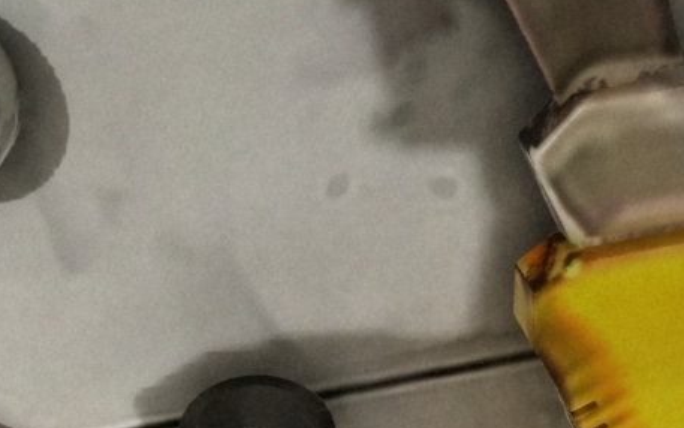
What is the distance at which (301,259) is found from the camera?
0.338ft

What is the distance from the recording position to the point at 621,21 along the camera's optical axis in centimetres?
8.6

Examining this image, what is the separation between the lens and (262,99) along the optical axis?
9.0cm

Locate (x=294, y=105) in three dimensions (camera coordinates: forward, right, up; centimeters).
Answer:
(9.1, -0.7, 1.4)

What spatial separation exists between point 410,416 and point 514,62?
64 millimetres

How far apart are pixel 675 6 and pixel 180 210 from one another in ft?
0.223

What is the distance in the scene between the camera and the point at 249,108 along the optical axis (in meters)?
0.091

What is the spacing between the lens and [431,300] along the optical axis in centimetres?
11.0

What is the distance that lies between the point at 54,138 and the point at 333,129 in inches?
1.46

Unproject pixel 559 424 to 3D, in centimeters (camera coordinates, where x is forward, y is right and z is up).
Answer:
(12.8, 3.9, -3.9)

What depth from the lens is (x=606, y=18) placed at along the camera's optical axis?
85mm

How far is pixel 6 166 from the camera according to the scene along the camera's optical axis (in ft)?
0.292

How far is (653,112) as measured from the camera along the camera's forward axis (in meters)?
0.088

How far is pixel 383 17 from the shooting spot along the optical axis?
88mm

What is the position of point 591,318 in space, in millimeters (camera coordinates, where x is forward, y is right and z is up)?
(99, 34, -15)

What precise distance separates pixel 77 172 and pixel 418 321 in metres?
0.058
